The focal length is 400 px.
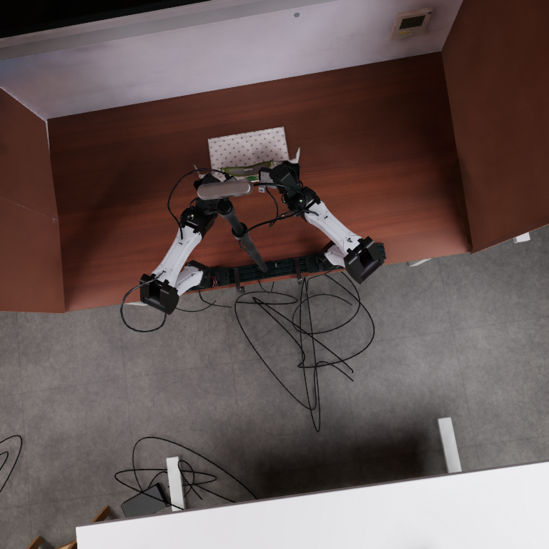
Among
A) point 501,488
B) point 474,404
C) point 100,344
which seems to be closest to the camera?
point 501,488

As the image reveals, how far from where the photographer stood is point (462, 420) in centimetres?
213.4

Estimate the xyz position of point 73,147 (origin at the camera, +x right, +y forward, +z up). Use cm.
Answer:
(-82.3, 165.5, 51.9)

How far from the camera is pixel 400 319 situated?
7.264 ft

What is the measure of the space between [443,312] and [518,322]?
0.394 metres

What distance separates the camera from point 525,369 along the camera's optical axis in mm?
2143

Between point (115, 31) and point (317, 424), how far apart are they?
195.9 centimetres

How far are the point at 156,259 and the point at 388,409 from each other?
1.447 meters

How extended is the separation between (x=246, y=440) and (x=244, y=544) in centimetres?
81.0

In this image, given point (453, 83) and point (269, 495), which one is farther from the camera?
point (269, 495)

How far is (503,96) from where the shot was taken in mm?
1145

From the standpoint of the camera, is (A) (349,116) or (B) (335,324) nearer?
(A) (349,116)

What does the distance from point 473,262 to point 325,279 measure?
32.08 inches

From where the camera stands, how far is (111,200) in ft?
5.308

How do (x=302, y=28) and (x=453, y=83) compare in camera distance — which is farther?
(x=453, y=83)

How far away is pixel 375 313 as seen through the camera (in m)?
2.227

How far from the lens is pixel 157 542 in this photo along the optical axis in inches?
55.25

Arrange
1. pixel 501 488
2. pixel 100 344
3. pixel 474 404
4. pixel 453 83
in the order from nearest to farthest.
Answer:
pixel 501 488 → pixel 453 83 → pixel 474 404 → pixel 100 344

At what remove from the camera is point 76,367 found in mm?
2299

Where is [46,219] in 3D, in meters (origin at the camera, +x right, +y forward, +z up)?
(-0.870, 1.541, 0.208)

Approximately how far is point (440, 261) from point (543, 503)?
122.1cm

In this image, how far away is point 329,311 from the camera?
2244mm

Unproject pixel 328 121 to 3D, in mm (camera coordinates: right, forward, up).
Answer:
(213, 1598, 603)
